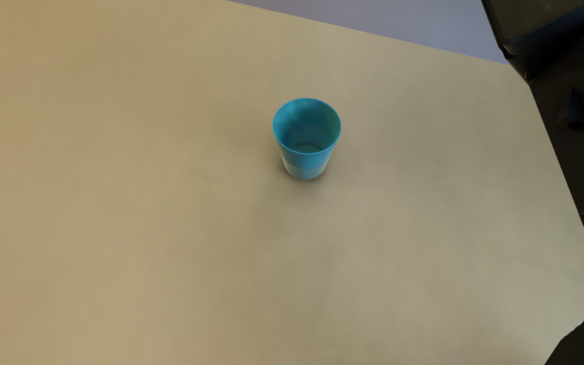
**distance from camera to the blue cup at (301,135)?
A: 250 mm B: 416 mm**
B: 416 mm

**When you look at this picture and think about how far things are from the camera, which would you say is nearer, the spot at pixel (205,317) or the spot at pixel (517,151)?
A: the spot at pixel (517,151) B: the spot at pixel (205,317)**
B: the spot at pixel (205,317)

**Which one's nearer, the spot at pixel (118,127) or the spot at pixel (485,347)?
A: the spot at pixel (485,347) B: the spot at pixel (118,127)**
A: the spot at pixel (485,347)

**Distance from camera: which is greater, the spot at pixel (254,196) or the spot at pixel (417,328)?
A: the spot at pixel (254,196) B: the spot at pixel (417,328)**
A: the spot at pixel (254,196)

**Based on this photo, what's the distance between the blue cup at (301,135) and the spot at pixel (517,151)?
A: 182 mm B: 310 mm**
B: 310 mm

